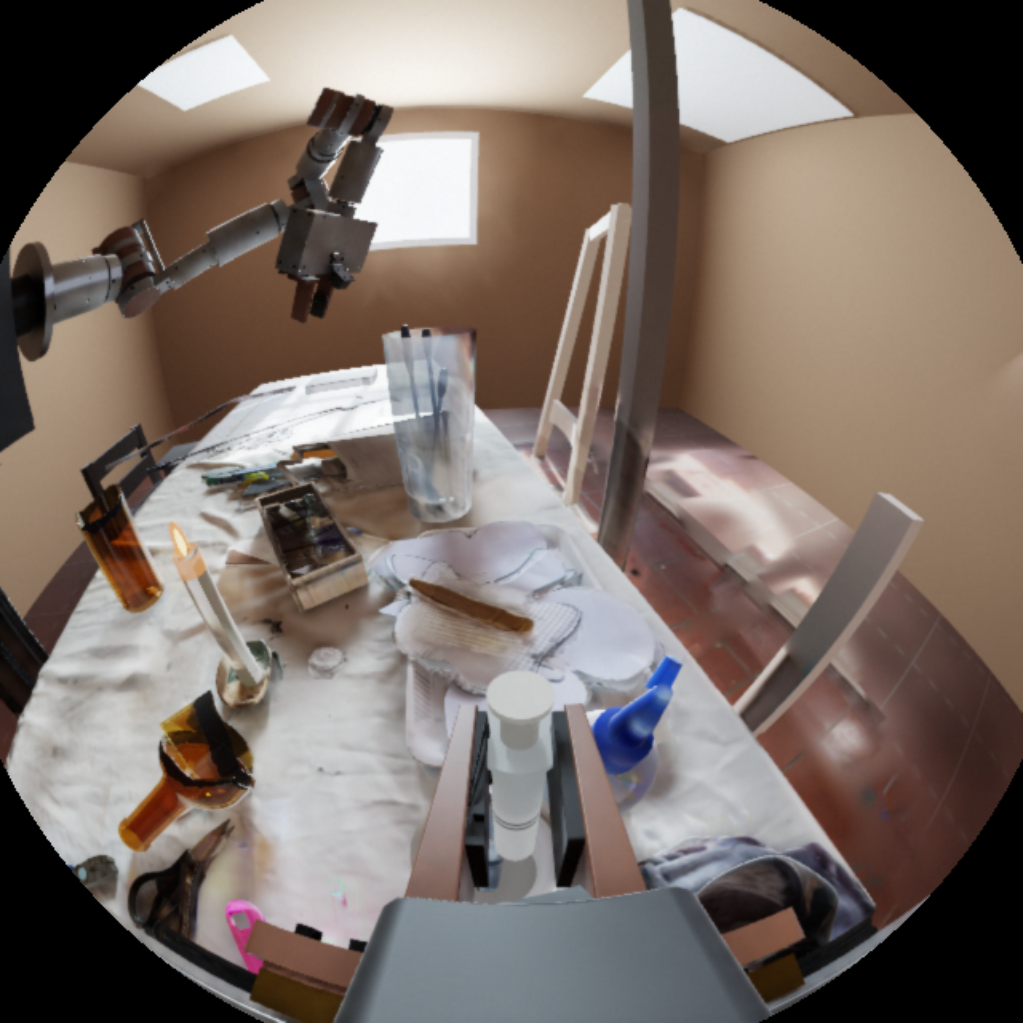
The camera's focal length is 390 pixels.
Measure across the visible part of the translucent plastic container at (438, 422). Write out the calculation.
Real size ~ 10.1 cm
Edges: (393, 425), (474, 425)
Size in pixels = 474 - 393 = 81 px
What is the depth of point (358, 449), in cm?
56.9
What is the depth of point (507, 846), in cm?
9.8
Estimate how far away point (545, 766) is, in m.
0.074
